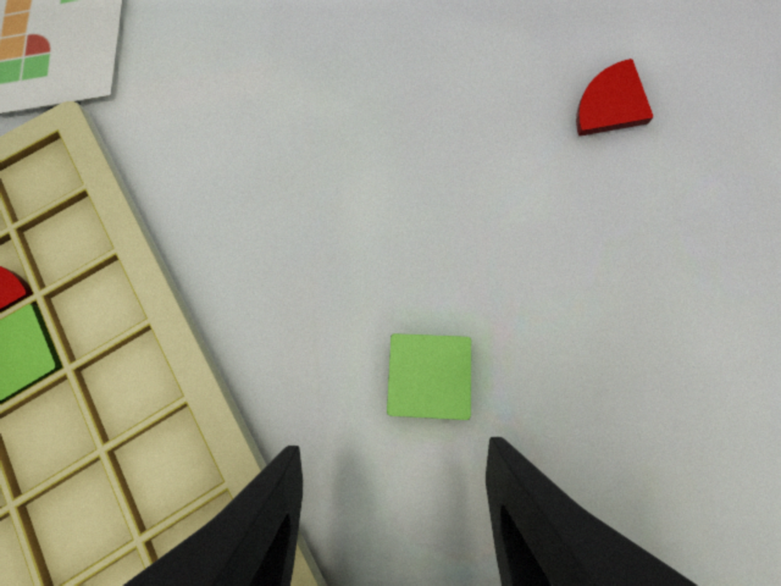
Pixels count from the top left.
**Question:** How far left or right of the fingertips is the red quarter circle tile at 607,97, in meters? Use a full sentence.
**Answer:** To be in line with the red quarter circle tile at 607,97, the fingertips should slide 0.075 meters to the right.

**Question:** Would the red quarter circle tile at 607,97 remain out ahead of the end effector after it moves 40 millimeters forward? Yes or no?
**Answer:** Yes.

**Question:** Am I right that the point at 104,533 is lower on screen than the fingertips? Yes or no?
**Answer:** Yes.

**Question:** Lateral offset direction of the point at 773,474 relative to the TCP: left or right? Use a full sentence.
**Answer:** The side of the gripper that the point at 773,474 is on is the right.

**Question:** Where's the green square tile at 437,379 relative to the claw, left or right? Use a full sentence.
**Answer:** In this image, the green square tile at 437,379 sits on the gripper's right.

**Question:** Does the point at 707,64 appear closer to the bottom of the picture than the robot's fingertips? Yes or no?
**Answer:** No.

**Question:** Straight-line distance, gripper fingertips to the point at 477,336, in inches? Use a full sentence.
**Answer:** Right now, the point at 477,336 is 2.1 inches from the gripper tips.

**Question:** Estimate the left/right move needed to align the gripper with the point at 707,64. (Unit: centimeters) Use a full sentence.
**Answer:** I need to move sideways to line up with the point at 707,64, and the move is 11.4 centimeters to the right.

